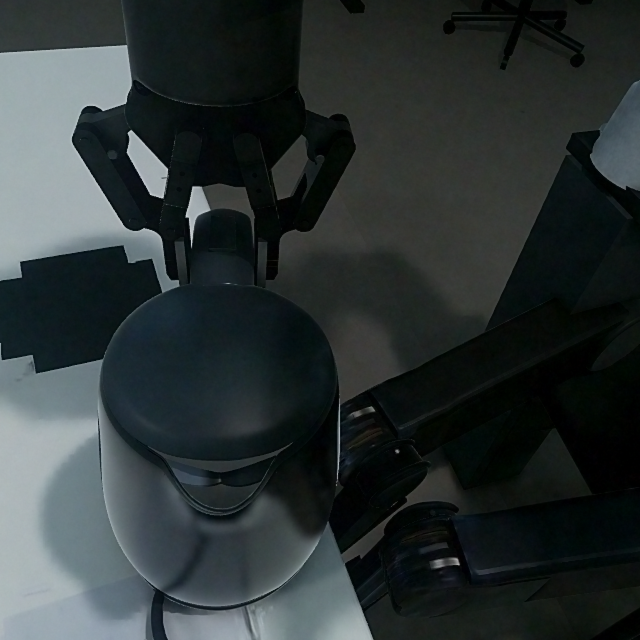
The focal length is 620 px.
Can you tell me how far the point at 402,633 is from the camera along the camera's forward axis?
3.737ft

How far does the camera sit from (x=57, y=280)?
0.612 meters

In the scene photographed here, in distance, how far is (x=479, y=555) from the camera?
0.677m

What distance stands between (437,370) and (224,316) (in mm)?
574

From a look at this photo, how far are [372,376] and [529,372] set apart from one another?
0.681 metres

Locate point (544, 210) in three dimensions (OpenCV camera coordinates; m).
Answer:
(0.335, -0.163, 0.925)

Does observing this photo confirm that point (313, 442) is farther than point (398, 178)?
No

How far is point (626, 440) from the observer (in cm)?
92.5

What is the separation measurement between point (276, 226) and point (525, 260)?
0.749 metres

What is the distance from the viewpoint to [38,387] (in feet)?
1.739

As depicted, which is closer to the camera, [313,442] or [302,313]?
[313,442]

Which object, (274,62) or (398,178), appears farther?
(398,178)

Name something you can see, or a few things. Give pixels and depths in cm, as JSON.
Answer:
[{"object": "black kettle", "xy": [217, 413], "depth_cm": 28.0}, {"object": "black power cord", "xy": [158, 609], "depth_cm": 41.0}]

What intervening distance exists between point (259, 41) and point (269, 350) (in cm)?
13.7

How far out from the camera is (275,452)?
451 mm

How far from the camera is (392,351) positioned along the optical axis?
157.9 centimetres

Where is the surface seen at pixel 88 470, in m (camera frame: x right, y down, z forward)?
(-0.181, 0.118, 0.485)

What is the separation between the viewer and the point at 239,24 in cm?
23.4
